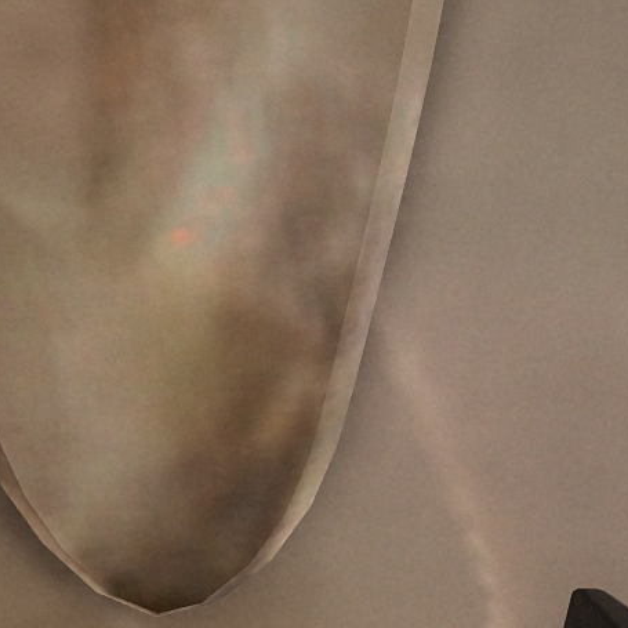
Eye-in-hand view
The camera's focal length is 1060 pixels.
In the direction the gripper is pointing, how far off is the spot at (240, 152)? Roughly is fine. Around 2 cm to go.
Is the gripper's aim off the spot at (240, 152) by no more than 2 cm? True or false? false
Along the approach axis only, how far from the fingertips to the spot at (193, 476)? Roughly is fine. About 2 cm, forward only.
